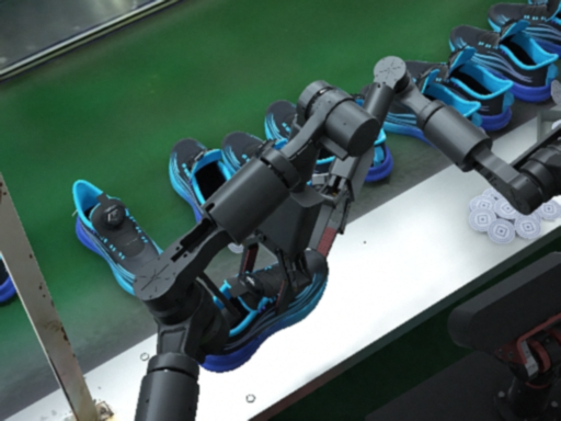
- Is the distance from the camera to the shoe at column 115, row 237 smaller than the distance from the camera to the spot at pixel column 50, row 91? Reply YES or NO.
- YES
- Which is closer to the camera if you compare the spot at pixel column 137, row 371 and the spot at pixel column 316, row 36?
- the spot at pixel column 137, row 371
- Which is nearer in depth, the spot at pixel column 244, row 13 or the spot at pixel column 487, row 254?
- the spot at pixel column 487, row 254
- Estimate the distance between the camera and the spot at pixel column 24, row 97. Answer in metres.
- 2.11 meters
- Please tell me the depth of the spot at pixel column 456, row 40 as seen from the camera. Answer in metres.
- 2.10 meters
